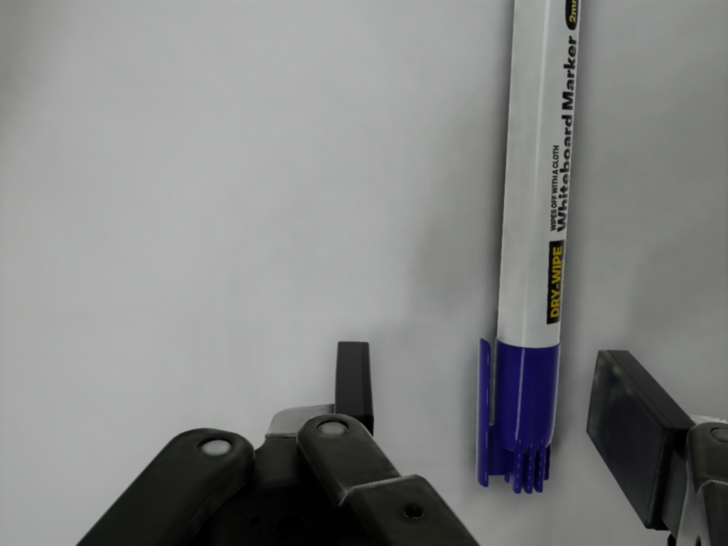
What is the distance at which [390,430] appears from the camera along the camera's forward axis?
197 millimetres

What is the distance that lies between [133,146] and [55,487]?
95 millimetres

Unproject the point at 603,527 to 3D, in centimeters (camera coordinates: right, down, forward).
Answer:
(6.5, 7.0, 20.2)

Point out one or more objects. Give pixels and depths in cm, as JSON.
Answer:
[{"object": "white pen", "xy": [547, 197], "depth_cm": 16.9}]

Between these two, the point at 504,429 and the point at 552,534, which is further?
the point at 552,534

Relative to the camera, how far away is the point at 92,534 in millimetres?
94

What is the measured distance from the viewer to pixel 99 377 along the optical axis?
19.5 centimetres

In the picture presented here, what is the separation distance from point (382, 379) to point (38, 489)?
0.10 m

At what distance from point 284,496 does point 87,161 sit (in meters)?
0.11

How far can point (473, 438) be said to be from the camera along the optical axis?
0.648ft

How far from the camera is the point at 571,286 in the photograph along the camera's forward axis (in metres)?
0.19

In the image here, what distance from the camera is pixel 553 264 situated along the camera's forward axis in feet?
0.57

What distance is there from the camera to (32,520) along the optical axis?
8.01 inches

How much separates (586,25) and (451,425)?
10.6 centimetres

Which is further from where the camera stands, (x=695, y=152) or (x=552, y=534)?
(x=552, y=534)

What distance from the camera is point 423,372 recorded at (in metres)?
0.19

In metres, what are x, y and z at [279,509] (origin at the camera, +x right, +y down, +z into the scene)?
(-0.013, 0.037, 0.116)
